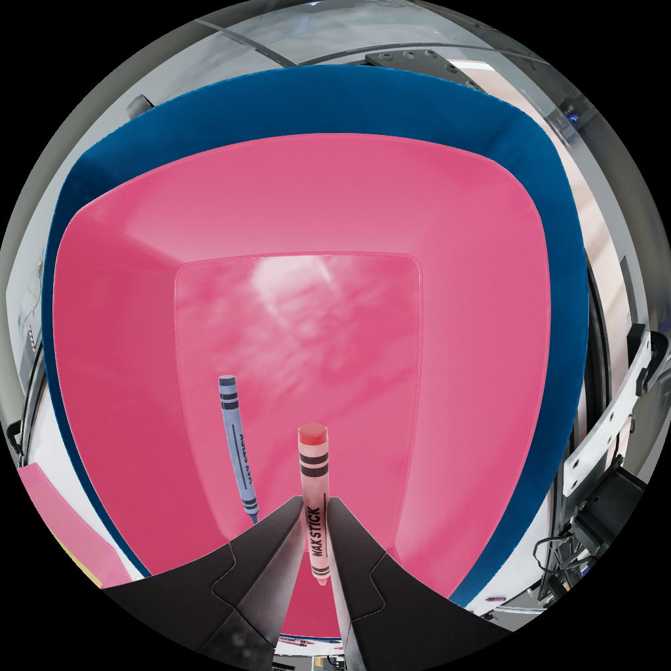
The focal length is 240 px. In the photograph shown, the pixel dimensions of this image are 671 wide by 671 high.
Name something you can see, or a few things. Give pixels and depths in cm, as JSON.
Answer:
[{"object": "red crayon", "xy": [312, 468], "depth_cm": 5.8}, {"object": "blue crayon", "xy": [232, 430], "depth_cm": 9.4}]

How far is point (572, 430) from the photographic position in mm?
96

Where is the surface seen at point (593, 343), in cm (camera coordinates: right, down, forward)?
(17.5, 0.6, 9.3)

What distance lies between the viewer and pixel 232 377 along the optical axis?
0.314 feet

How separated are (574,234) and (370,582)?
0.096m

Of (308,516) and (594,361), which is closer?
(308,516)

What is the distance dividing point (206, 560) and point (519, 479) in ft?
0.323

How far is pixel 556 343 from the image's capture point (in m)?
0.051

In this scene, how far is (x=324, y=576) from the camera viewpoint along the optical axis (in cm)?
6.3

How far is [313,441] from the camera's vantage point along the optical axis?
0.057 metres

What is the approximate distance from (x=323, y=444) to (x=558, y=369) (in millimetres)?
74

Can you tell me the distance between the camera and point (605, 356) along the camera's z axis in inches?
3.63

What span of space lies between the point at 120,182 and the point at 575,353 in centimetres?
18.6

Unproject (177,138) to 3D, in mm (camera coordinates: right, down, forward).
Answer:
(-57, -71, 51)

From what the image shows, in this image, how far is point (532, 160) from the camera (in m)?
0.046

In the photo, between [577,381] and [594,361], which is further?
[594,361]

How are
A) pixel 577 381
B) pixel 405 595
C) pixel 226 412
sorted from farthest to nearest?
pixel 226 412 → pixel 577 381 → pixel 405 595

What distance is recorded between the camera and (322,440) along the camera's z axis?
5.8cm
